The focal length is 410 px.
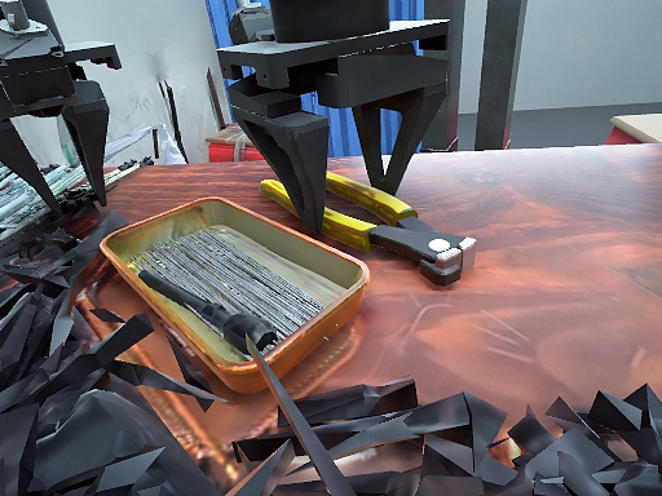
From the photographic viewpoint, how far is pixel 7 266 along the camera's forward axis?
0.731 ft

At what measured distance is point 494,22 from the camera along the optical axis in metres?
0.604

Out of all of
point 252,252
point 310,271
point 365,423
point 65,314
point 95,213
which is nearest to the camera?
point 365,423

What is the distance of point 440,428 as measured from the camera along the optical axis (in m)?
0.120

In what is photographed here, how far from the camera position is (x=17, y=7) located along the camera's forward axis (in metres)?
0.161

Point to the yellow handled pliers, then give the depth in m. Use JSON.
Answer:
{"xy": [419, 244], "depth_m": 0.202}

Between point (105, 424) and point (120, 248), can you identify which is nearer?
point (105, 424)

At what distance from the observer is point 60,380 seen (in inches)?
5.34

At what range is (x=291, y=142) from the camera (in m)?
0.179

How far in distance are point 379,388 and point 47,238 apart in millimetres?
212

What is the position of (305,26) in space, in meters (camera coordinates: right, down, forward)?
(-0.011, -0.097, 0.179)

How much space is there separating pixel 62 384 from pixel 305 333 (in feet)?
0.269

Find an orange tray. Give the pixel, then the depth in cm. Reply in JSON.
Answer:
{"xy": [164, 244], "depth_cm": 24.6}

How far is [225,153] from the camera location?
4.220ft

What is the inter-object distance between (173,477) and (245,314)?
71mm

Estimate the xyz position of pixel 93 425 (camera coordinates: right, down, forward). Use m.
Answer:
(-0.064, 0.048, 0.111)

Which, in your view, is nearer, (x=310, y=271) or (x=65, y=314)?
(x=65, y=314)

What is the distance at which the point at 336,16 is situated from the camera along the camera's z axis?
17.5cm

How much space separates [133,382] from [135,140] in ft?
2.497
